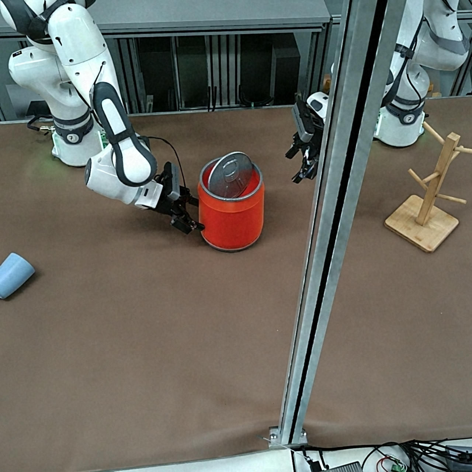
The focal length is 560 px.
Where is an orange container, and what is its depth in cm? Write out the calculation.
Location: (229, 230)
Edge pixels: (203, 224), (263, 222)
Size in the image = sqrt((263 - 203)^2 + (224 - 222)^2) = 60 px
Real size: about 16.8 cm
Depth = focal length * real size / size in the image = 560 * 16.8 / 60 = 156.8 cm
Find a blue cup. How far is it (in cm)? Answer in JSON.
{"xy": [18, 272], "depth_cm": 146.6}
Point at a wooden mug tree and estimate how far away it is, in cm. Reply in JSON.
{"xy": [429, 220], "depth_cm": 164.2}
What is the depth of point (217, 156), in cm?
183.5
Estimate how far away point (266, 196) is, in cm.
172.0
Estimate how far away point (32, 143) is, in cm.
187.6
